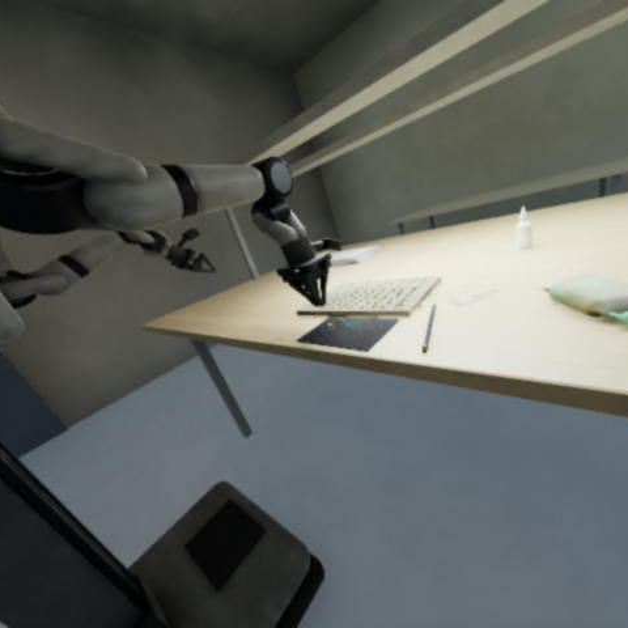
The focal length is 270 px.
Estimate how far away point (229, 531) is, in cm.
76.0
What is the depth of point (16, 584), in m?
0.43
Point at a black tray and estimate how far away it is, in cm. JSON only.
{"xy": [335, 338], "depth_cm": 48.7}
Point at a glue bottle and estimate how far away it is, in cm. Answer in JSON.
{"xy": [526, 236], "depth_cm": 66.7}
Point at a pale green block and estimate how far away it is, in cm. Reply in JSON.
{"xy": [619, 297], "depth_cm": 32.2}
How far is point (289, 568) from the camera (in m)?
0.65
